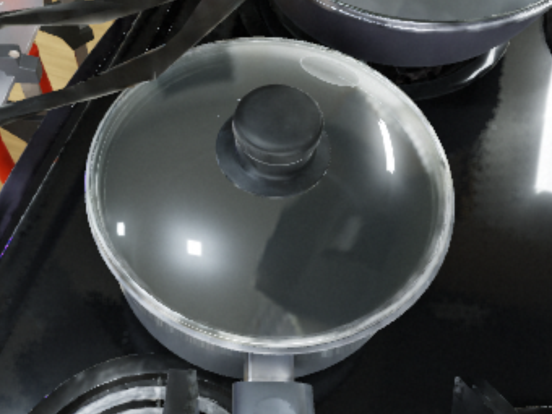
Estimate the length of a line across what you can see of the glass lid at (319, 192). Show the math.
Real size ~ 18.7 cm
Endpoints: (86, 192), (452, 192)
Size in pixels = 452 - 86 = 366 px
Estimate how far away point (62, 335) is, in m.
0.36
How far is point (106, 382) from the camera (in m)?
0.34
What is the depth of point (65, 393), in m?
0.34
